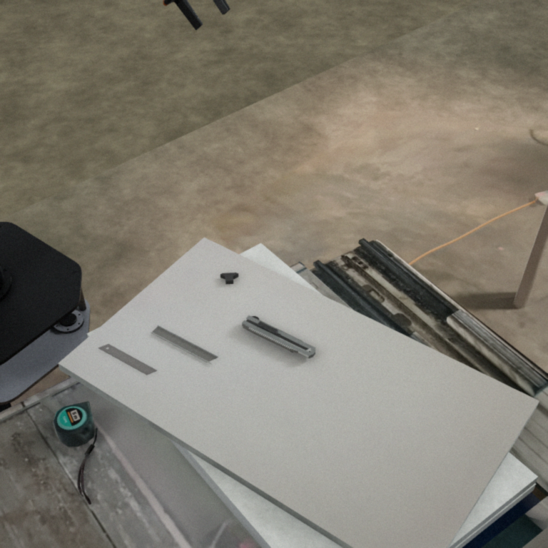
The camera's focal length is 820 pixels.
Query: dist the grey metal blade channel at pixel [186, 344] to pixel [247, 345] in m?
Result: 0.11
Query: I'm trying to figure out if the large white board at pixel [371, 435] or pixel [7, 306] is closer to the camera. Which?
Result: large white board at pixel [371, 435]
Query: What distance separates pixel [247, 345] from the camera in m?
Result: 1.45
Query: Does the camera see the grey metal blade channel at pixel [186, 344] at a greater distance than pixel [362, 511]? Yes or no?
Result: Yes
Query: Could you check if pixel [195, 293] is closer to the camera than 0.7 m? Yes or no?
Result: No
